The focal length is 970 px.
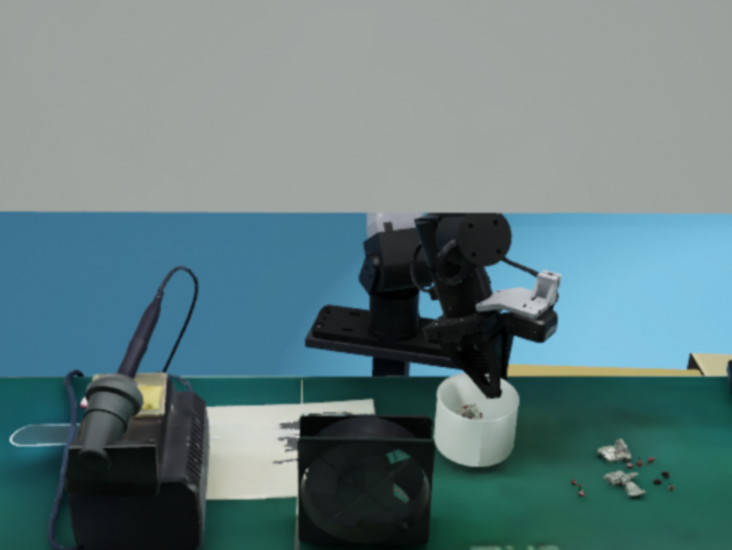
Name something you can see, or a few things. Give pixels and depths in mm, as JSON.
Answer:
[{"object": "white cup", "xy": [461, 433], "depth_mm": 999}, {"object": "black soldering iron", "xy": [127, 365], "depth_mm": 897}, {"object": "soldering station", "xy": [153, 530], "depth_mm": 888}, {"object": "soldering iron holder", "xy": [123, 433], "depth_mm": 859}, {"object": "black fan", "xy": [349, 491], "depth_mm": 897}]

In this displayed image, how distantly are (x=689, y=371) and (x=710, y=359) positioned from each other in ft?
0.22

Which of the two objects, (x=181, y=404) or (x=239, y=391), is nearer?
(x=181, y=404)

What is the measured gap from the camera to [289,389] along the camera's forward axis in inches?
45.02

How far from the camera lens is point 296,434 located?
106.5 centimetres

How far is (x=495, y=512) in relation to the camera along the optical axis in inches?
38.11

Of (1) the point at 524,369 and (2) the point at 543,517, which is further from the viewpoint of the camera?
(1) the point at 524,369

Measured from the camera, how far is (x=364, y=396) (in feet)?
3.72

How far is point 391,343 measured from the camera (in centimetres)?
120.8

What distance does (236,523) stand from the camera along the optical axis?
945 millimetres

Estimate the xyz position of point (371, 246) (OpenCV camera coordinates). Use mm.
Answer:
(7, -34, 1165)

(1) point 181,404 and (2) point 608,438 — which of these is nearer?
(1) point 181,404

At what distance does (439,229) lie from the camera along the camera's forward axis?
0.97 meters

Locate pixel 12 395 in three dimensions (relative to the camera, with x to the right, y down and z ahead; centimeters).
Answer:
(-40.9, 13.9, 112.0)

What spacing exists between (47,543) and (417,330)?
518 millimetres

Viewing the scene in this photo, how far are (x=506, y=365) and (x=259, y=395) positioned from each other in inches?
11.46

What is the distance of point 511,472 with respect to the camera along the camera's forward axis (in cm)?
102.2

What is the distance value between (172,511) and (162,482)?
34 mm
